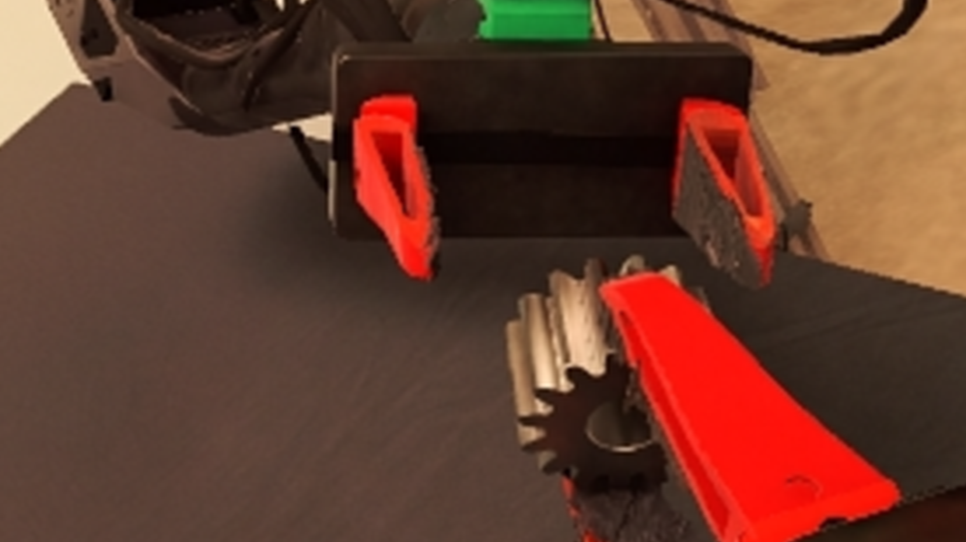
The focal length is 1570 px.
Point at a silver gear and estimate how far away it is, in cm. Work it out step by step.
Location: (572, 389)
Endpoints: (572, 280), (595, 475)
Size in pixels = √((595 − 572)² + (475 − 280)²) = 196 px
Real size ≈ 4.0 cm
Depth = focal length × real size / size in pixels = 1570 × 4.0 / 196 = 32.0 cm
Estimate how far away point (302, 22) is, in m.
0.60
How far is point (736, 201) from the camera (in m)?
0.36
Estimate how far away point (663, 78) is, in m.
0.40
